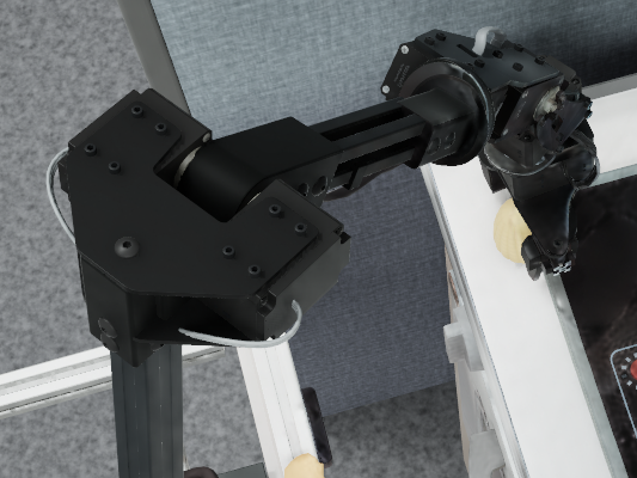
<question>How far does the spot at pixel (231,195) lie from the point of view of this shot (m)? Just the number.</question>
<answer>0.638</answer>
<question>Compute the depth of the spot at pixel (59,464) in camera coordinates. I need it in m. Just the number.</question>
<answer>1.669</answer>
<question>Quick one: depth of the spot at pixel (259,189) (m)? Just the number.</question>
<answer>0.643</answer>
